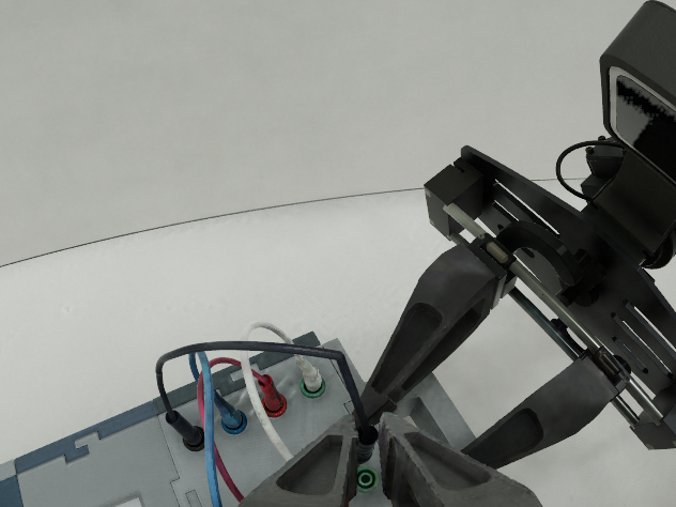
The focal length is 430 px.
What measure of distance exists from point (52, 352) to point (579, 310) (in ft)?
1.309

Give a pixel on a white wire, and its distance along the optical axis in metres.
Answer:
[250, 387], 0.123 metres

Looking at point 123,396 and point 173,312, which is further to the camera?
point 173,312

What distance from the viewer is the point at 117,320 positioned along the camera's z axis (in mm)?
340

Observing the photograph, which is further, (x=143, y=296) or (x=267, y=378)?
(x=143, y=296)

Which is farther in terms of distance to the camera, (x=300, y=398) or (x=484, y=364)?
(x=484, y=364)

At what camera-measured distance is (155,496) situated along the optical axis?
0.569 feet

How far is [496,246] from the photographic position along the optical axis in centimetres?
15.6

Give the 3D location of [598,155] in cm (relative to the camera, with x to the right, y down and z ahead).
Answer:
(12.4, -5.1, 17.6)

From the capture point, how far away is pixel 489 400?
0.302m

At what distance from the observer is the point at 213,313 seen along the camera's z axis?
0.348m

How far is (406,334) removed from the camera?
0.151m

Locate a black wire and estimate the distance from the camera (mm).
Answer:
(271, 348), 112 mm

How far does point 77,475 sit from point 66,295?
23.2 cm

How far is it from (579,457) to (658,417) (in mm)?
201

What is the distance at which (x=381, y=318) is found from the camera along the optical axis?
13.76 inches

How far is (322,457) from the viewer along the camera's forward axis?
0.339 ft

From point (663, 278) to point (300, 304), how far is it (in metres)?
0.415

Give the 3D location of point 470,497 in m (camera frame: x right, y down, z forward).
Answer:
(0.026, 0.047, 0.070)
